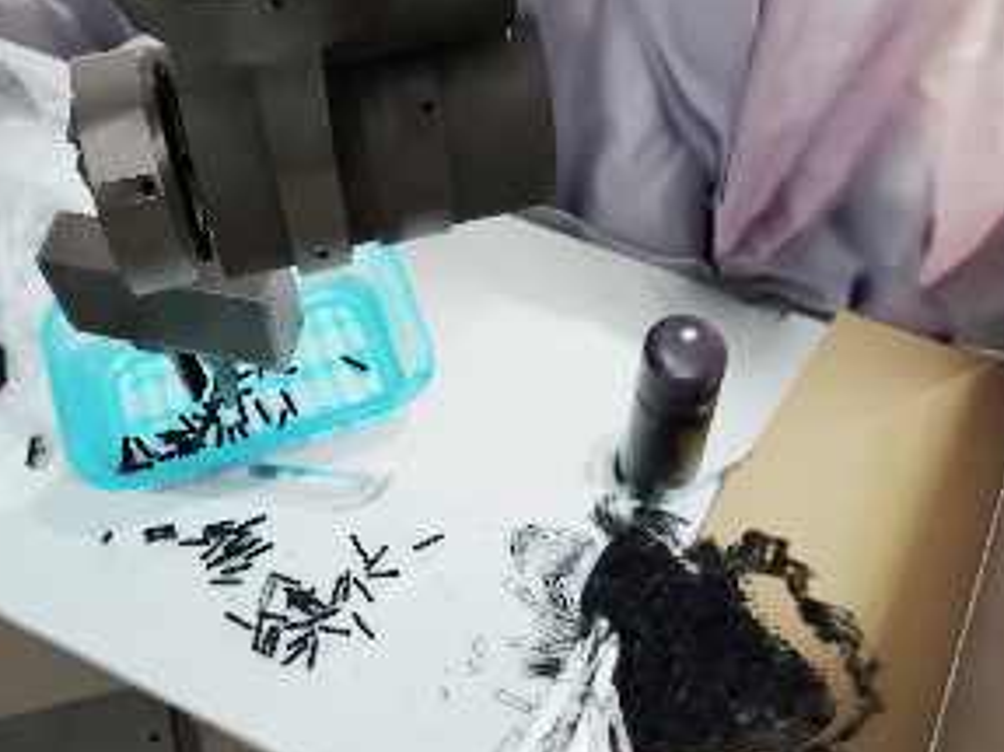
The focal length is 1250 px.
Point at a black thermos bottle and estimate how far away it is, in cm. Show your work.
Position in the image: (655, 442)
Endpoints: (626, 435), (702, 455)
Apparent size = sqrt((702 - 626)^2 + (455 - 435)^2) = 79 px
Real size ≈ 5.6 cm
Distance = focal length * real size / apparent size = 1250 * 5.6 / 79 = 88.6 cm
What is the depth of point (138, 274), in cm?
40.9
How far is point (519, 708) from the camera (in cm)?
90.4
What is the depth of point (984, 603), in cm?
87.6
